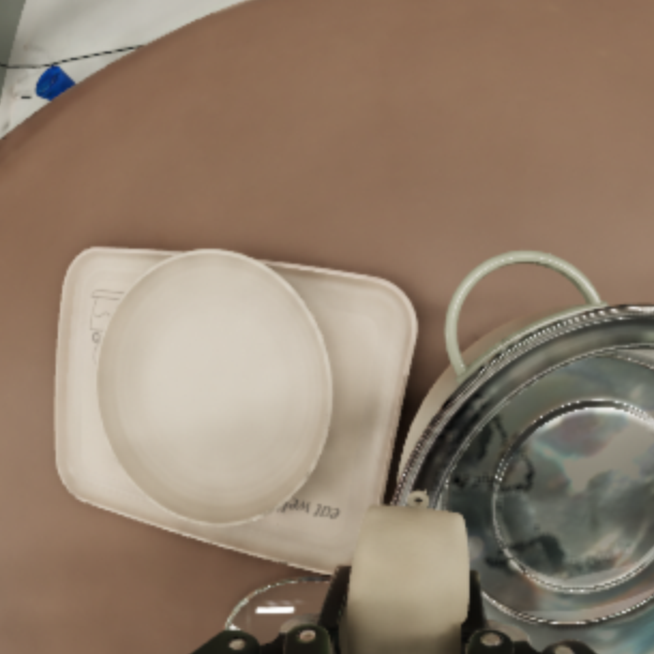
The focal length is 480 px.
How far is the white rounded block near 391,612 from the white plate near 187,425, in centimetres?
Approximately 28.0 cm
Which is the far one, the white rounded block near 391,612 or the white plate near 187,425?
The white plate
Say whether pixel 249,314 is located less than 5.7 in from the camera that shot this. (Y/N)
N
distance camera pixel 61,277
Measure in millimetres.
Approximately 404 mm
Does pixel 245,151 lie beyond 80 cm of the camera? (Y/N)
N
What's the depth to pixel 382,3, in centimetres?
Approximately 33.1 cm
